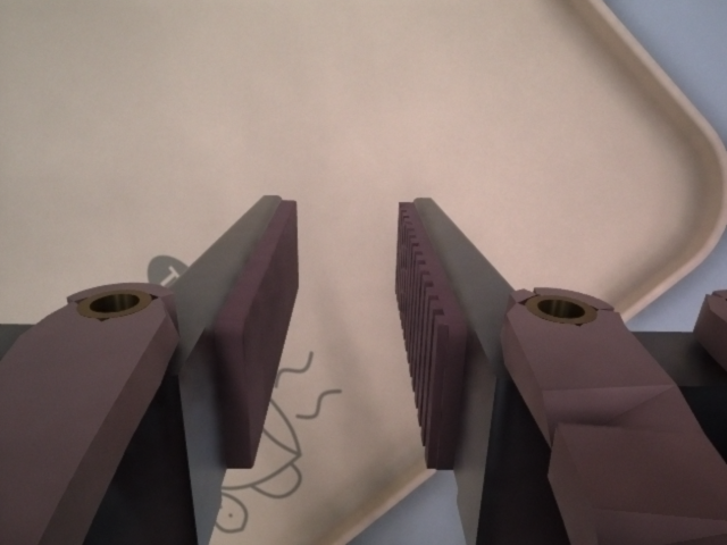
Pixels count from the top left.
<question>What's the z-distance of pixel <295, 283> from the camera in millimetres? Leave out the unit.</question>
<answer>109</answer>
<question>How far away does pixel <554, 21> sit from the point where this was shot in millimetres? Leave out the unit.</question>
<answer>192</answer>
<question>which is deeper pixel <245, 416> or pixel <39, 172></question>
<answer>pixel <39, 172></answer>
